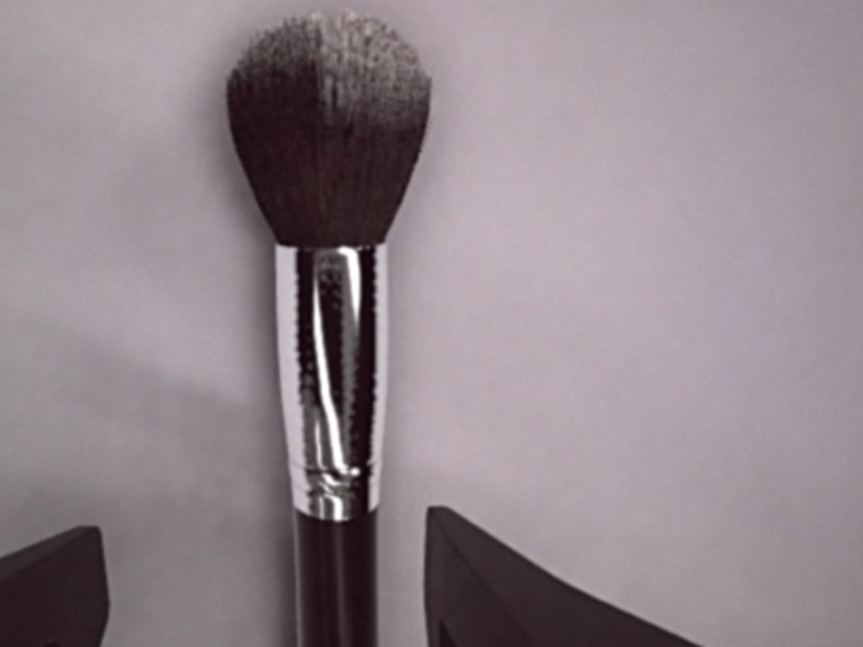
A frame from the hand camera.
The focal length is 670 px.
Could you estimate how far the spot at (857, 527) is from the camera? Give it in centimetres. I'd say 18.0 cm.
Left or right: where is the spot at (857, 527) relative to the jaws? Right, as far as I can tell.
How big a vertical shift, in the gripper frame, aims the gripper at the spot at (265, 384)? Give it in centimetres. Around 0.6 cm up, I think.
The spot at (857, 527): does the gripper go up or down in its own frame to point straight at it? It's down.
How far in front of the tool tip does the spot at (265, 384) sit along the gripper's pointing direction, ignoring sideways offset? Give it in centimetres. Approximately 4.6 cm.
